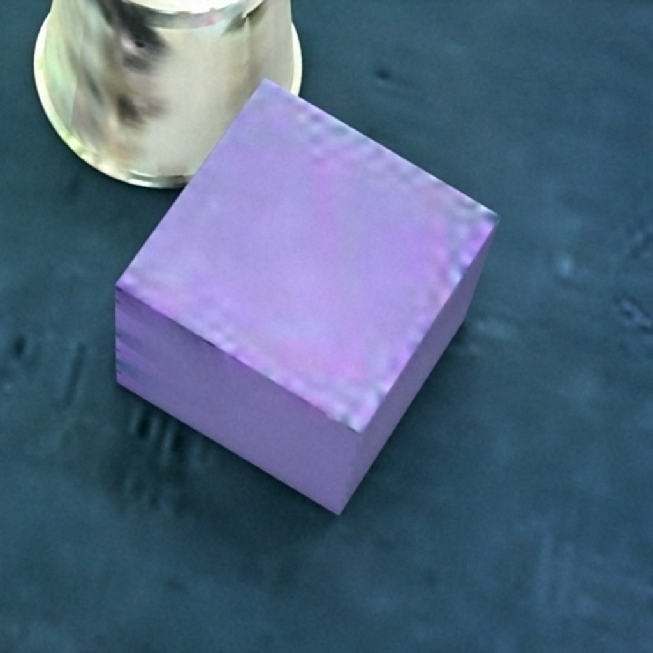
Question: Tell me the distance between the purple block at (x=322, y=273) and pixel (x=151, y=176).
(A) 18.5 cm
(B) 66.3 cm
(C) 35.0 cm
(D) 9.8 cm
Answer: D

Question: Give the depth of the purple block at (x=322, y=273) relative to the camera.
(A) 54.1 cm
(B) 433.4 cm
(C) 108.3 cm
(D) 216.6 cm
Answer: A

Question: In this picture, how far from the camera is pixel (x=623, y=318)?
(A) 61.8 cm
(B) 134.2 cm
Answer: A

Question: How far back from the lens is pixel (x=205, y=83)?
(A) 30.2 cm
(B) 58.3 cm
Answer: B

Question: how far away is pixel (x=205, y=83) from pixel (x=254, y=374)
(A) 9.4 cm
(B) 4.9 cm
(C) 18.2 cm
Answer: A

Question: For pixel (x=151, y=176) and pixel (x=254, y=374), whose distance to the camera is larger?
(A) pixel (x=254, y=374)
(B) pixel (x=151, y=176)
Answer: B

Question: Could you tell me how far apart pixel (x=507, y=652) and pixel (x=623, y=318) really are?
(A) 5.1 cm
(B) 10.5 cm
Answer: B

